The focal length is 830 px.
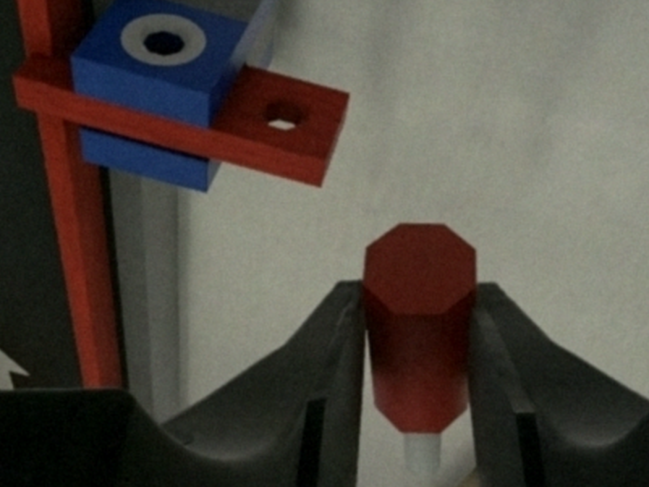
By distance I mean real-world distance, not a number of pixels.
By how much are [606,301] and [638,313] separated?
0.043 feet

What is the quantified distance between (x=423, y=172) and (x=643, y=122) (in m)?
0.073

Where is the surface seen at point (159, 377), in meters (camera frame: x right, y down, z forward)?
(-0.069, 0.056, 0.370)

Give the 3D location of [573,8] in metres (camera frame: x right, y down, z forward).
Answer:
(0.066, -0.062, 0.211)

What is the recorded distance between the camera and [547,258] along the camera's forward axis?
28.8 centimetres

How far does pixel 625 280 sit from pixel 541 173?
0.059 meters

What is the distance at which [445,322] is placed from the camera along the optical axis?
0.422 feet

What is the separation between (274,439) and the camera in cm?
7.8

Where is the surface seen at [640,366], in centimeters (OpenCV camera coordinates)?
(12.5, 4.9, 32.2)

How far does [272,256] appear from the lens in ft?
1.069

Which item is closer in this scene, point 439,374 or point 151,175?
point 439,374

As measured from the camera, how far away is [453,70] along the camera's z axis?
0.777ft

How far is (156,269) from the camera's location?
1.021 feet

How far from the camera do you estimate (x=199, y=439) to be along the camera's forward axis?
7.9 centimetres

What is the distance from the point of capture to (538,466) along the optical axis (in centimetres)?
8.1

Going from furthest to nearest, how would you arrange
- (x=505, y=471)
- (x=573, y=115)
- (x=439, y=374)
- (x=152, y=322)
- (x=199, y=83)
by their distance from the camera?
(x=152, y=322)
(x=573, y=115)
(x=199, y=83)
(x=439, y=374)
(x=505, y=471)

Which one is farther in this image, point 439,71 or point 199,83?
point 439,71

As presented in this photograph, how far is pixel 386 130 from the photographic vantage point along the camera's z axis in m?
0.262

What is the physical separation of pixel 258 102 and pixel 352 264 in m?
0.123

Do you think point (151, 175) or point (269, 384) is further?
point (151, 175)

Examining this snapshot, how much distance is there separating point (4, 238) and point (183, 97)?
0.462ft

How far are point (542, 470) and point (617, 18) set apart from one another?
16.3cm

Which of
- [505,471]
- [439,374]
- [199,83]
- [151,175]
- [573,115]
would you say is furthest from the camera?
[573,115]
